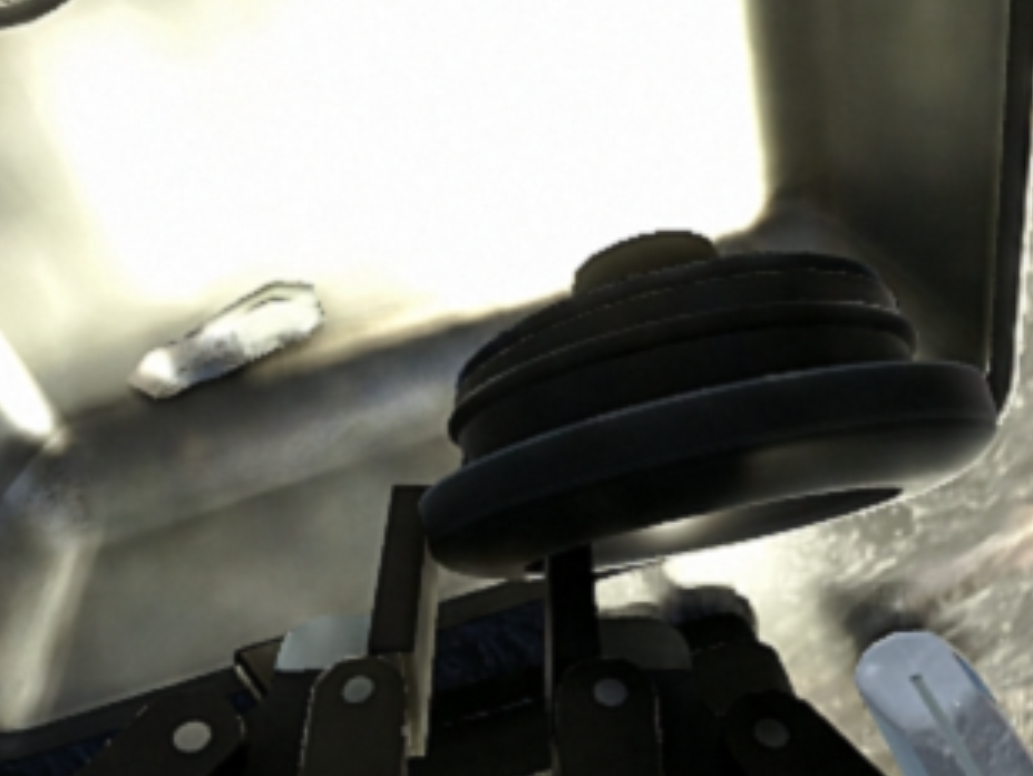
Q: Let's figure out how wide the black round stopper is. Tell me briefly.
A: That'd be about 0.068 m.
Q: Report the depth value at the white scrap. Tell me briefly.
A: The white scrap sits about 0.396 m away.
